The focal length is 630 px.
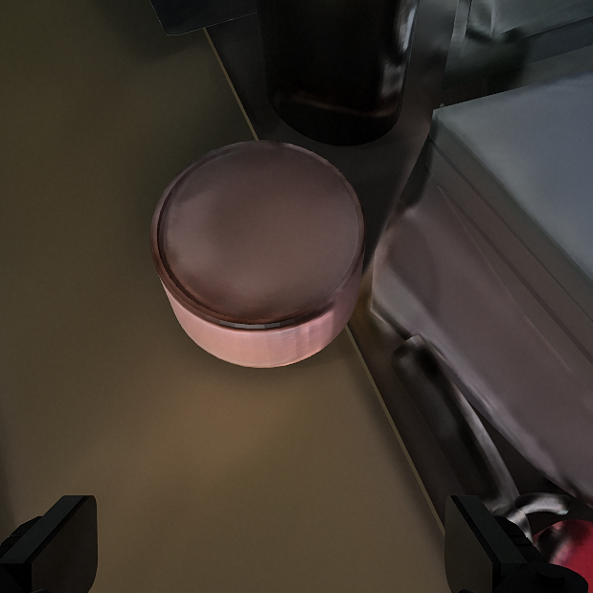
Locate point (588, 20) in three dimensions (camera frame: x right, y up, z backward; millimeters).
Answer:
(145, 137, -311)

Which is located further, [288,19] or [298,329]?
[288,19]

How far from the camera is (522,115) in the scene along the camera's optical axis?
8.91 inches

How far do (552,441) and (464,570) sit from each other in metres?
0.12

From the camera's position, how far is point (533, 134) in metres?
0.22

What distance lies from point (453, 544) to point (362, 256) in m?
0.12

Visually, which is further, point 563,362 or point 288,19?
point 288,19

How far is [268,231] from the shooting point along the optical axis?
0.25 m

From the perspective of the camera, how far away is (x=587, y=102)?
0.23 metres

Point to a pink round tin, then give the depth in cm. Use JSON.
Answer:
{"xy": [245, 356], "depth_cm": 25.9}

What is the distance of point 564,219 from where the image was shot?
20.4cm

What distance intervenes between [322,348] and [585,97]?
139mm

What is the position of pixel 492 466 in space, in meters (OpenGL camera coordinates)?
(0.078, -0.067, -0.248)

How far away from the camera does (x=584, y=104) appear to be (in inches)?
8.86

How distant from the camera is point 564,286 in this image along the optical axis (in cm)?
20.9

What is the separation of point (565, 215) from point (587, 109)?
47mm

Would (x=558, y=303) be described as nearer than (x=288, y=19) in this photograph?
Yes

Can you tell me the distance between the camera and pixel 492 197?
0.737 ft
